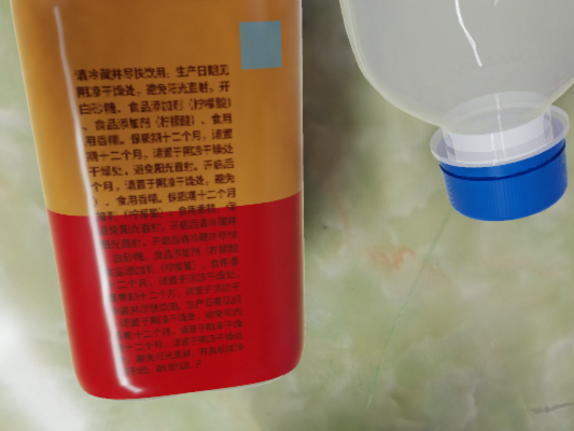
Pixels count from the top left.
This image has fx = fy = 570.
> How far does pixel (x=68, y=293) lie from the point of view of this shot?
Options: 32 cm | 54 cm | 12 cm | 19 cm
12 cm
> distance from pixel (x=73, y=65) to pixel (x=220, y=138)? Round it.
3 cm.
> Judging from the image, how far is the plastic bottle at pixel (x=181, y=188) from pixel (x=313, y=300)?
Options: 6 cm | 9 cm
9 cm
> Give the depth of pixel (x=51, y=306) relative to the camera.
Options: 7 cm | 11 cm | 17 cm
17 cm
